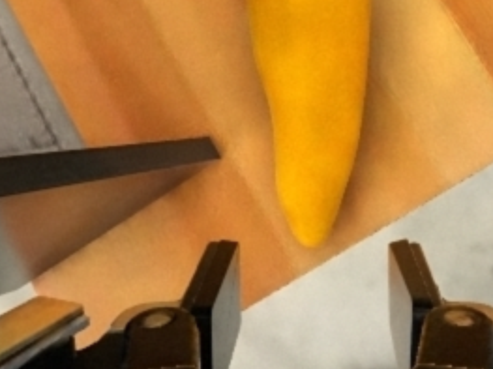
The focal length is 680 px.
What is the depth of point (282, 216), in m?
0.234
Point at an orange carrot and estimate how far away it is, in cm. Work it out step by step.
Location: (302, 14)
Endpoints: (247, 5), (370, 12)
Apparent size = √((370 - 247)² + (12 - 5)²) = 123 px
Actual size ≈ 3.8 cm
Depth = focal length · actual size / apparent size = 680 · 3.8 / 123 = 21.0 cm
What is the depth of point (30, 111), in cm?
24.1
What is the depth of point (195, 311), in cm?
12.2
